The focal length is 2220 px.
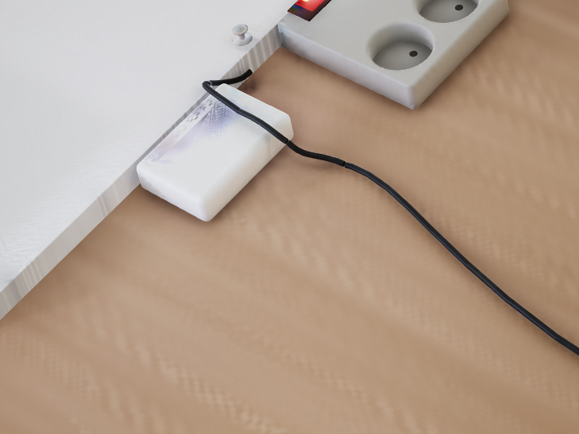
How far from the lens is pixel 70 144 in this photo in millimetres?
1274

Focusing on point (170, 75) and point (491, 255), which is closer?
point (491, 255)

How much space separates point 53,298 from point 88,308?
2.2cm

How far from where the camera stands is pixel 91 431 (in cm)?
116.0

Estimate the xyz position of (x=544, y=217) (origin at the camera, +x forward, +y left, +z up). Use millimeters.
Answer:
(1208, -139, 0)

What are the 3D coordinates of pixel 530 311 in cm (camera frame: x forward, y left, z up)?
(116.7, -12.7, -5.0)

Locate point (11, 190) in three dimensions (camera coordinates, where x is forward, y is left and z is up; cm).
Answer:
(125.8, 15.8, 1.5)

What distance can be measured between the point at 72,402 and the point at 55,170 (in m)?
0.154

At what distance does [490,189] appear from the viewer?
122.7 cm

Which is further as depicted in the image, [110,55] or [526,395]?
[110,55]

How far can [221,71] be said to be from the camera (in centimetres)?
129.5

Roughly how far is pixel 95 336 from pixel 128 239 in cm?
6.9

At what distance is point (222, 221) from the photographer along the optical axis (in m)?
1.242

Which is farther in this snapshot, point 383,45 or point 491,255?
point 383,45

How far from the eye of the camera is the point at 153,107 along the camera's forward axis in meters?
1.284

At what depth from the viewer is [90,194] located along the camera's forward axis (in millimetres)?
1246

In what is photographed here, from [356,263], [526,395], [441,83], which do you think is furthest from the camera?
[441,83]

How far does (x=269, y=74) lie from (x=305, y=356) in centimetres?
21.4

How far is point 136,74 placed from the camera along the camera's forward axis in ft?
4.277

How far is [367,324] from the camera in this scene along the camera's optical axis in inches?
46.40

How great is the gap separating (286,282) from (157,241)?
82mm

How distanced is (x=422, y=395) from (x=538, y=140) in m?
0.184

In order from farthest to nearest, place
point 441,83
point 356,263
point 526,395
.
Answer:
point 441,83, point 356,263, point 526,395
